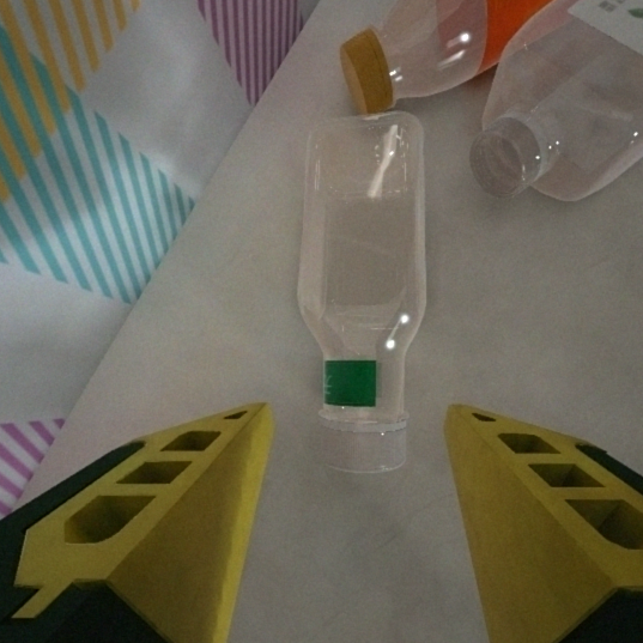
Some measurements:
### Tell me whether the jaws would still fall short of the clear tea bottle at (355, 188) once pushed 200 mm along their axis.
no

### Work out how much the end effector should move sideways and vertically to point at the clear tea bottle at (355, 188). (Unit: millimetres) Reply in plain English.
Aligning the claw with the clear tea bottle at (355, 188) in the gripper frame takes 2 mm left and 68 mm up.

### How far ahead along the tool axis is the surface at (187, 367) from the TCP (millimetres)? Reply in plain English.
Looking down the gripper's axis, the fingertips are behind the surface at (187, 367) by 74 mm.

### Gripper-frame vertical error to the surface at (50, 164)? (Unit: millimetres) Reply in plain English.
For the arm to point straight at the surface at (50, 164), its up/down shift in the tool frame is 77 mm up.

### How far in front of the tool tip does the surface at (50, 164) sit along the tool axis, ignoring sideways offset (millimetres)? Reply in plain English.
Counting only the direction the gripper points, the surface at (50, 164) is ahead of the jaw tips by 85 mm.

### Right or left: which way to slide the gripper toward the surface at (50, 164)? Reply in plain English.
To bring the tool in line with the surface at (50, 164), nudge it left.

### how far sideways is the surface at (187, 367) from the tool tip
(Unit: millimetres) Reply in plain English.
Seen from the wrist camera, the surface at (187, 367) is offset from the fingertips by 112 mm left.

